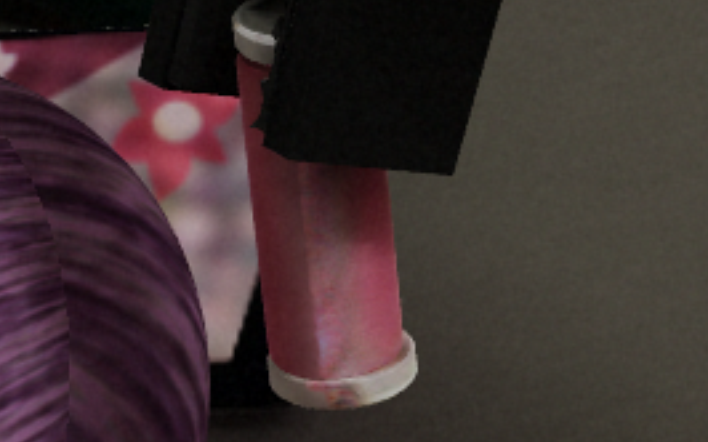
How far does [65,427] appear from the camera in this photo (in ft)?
1.956

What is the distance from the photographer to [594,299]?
2.598ft

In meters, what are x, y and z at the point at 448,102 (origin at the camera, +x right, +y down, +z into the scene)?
(0.013, -0.016, 0.555)

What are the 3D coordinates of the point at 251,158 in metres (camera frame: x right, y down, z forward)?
(-0.014, -0.009, 0.566)

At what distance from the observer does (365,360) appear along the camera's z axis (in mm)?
574

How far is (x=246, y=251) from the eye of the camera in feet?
2.498

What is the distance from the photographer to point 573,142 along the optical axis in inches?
33.72

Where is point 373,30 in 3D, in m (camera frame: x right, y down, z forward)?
(0.003, -0.025, 0.543)

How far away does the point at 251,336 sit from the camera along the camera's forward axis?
2.481ft

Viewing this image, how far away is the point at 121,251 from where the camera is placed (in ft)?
2.051

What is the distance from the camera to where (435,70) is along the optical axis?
551mm

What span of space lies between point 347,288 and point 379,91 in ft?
0.114

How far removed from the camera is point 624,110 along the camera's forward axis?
86.9cm
